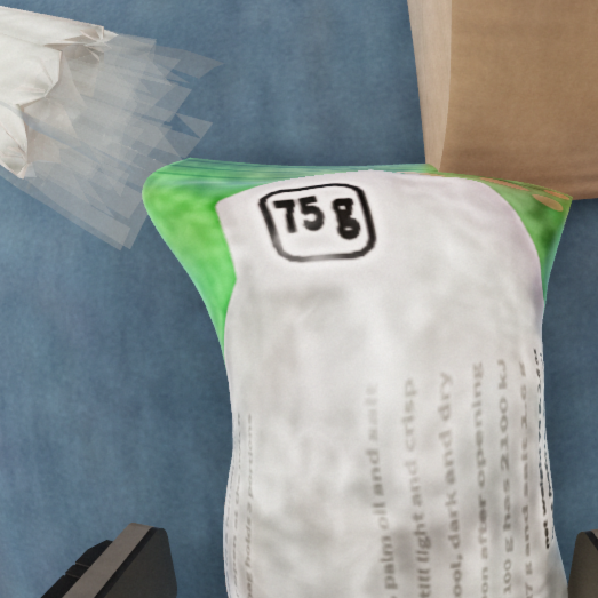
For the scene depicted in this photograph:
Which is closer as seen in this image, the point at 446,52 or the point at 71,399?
the point at 446,52

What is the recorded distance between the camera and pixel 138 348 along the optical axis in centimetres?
14.6

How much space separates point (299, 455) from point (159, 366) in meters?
0.073

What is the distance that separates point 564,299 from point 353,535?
9.0 centimetres

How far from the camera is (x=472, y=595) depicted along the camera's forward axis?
0.079 meters

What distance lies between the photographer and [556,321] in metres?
0.129

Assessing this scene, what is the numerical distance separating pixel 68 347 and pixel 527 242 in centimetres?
13.2

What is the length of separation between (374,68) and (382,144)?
0.088 feet

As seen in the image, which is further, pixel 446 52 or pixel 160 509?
pixel 160 509

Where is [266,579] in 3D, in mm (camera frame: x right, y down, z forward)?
(-7, 51, 86)

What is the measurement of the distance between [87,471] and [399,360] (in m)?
0.110

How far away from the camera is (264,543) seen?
85mm

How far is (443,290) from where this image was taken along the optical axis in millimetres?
87

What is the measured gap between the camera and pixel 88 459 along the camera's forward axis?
0.474 feet

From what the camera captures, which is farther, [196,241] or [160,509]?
[160,509]

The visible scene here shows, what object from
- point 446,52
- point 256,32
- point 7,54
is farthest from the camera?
point 256,32

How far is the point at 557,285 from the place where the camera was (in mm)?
130

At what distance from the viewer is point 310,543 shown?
81 mm

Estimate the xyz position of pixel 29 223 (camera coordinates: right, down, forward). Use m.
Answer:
(-0.092, -0.021, 0.159)

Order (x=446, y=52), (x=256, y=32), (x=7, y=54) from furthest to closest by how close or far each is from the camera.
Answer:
1. (x=256, y=32)
2. (x=7, y=54)
3. (x=446, y=52)

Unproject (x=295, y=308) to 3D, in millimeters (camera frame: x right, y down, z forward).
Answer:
(-1, 2, 90)

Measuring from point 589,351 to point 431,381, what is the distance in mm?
72

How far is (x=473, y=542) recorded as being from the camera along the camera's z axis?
81 millimetres
